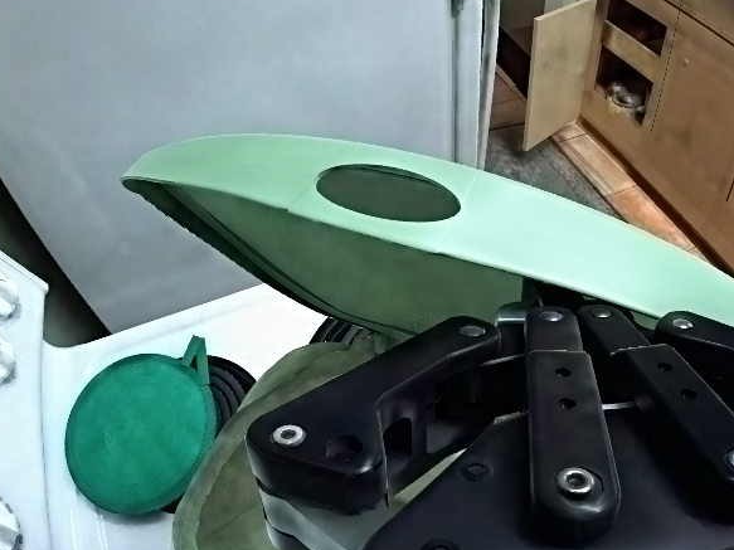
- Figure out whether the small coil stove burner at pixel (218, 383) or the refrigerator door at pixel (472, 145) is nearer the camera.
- the small coil stove burner
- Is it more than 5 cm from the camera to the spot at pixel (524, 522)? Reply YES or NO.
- YES
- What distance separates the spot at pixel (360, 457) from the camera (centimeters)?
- about 7.9 cm
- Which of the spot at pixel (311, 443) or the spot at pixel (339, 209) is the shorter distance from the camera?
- the spot at pixel (311, 443)
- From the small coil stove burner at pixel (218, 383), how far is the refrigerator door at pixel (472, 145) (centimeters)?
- about 59.6 cm
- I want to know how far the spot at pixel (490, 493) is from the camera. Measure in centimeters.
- about 7.4 cm
